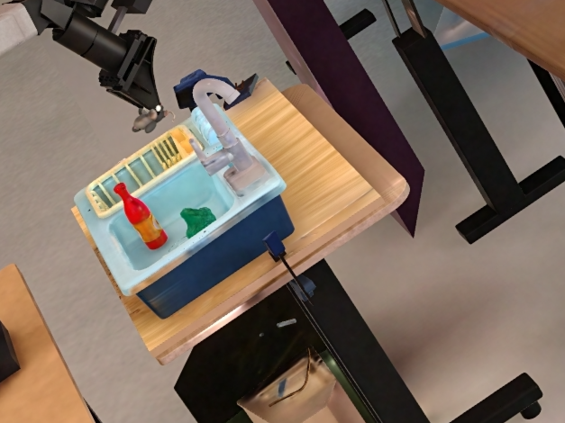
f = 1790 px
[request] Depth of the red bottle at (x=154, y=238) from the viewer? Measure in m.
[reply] 2.58 m.
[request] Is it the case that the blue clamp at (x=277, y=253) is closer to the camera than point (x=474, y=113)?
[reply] Yes.
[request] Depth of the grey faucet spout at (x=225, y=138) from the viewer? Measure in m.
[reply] 2.47 m.
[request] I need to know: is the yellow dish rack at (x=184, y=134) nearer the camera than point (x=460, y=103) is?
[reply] Yes.
